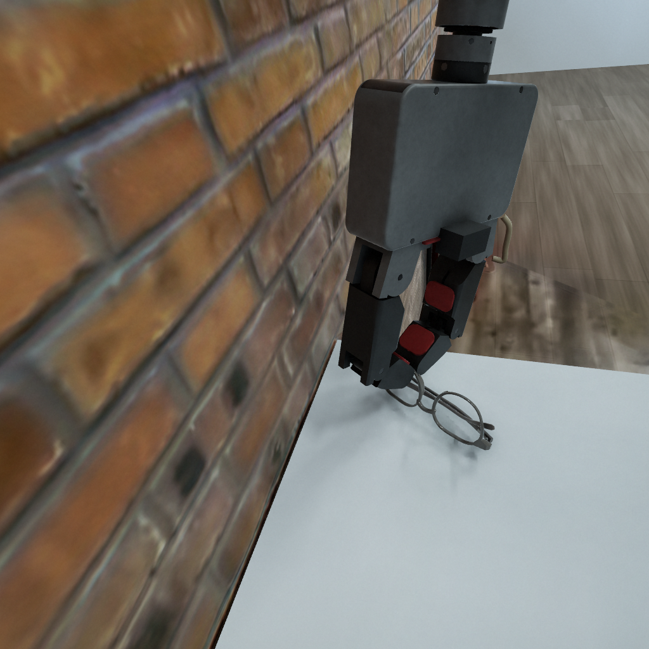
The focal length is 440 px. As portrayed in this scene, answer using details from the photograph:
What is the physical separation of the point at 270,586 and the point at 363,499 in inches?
4.36

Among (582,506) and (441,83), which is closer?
(441,83)

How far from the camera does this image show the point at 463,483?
0.420m

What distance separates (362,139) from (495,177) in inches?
5.68

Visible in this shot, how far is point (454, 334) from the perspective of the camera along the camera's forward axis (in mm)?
475

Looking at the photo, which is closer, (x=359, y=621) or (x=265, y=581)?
(x=359, y=621)

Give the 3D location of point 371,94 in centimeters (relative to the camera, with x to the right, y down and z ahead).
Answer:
(3.2, -15.5, 29.5)

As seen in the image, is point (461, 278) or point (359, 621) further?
point (461, 278)

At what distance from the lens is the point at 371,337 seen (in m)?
0.381

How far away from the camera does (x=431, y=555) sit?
0.375 m

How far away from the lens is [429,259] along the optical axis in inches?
63.28

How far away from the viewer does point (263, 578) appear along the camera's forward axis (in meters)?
0.379

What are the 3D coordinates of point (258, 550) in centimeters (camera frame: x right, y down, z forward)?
(-6.0, 20.4, 39.7)

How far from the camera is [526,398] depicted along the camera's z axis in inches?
19.07

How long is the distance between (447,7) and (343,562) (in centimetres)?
43.6

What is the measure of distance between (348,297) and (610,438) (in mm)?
301

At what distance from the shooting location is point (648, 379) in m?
0.483
